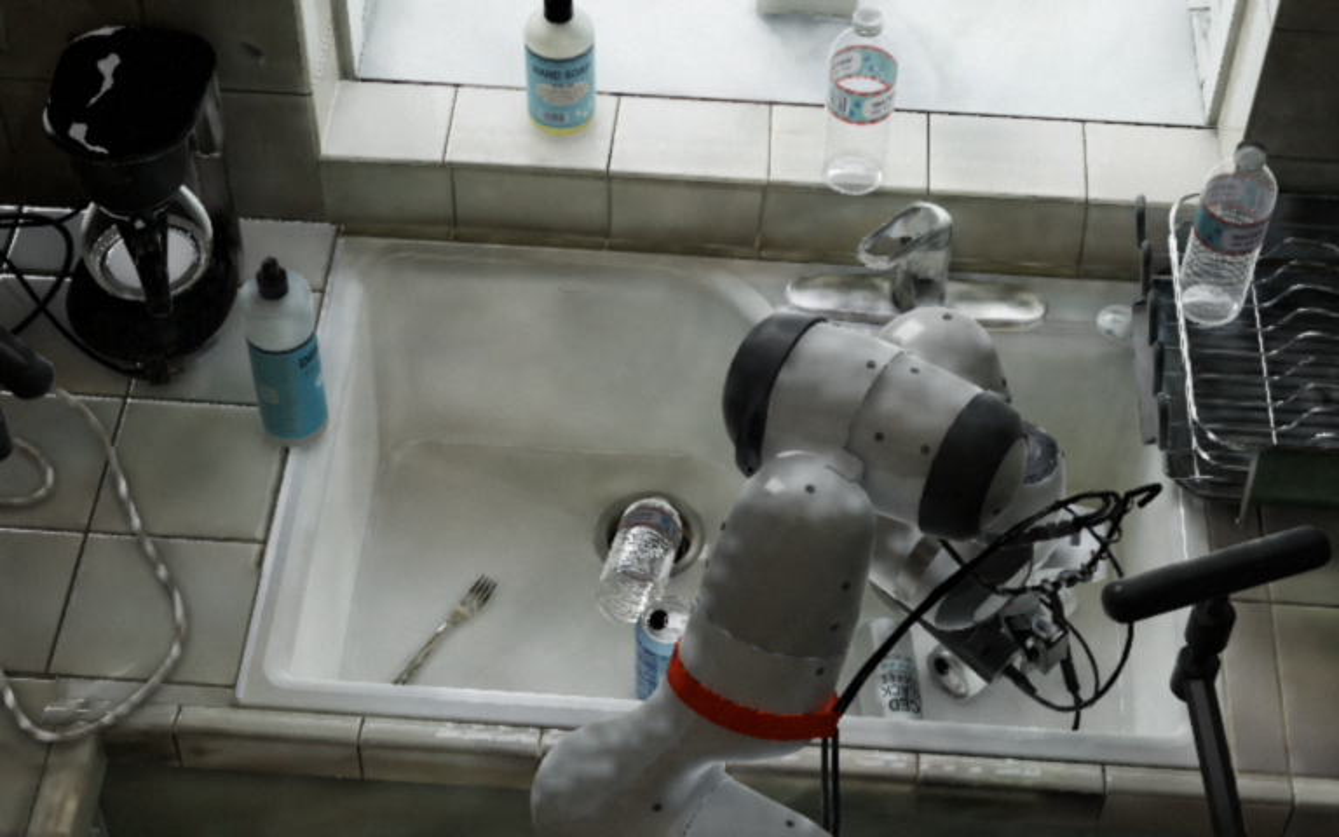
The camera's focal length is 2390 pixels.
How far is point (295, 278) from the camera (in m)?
2.073
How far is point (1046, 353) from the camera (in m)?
2.305
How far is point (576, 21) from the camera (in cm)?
224.2
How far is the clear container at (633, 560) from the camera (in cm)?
231.6
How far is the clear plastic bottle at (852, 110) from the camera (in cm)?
221.4
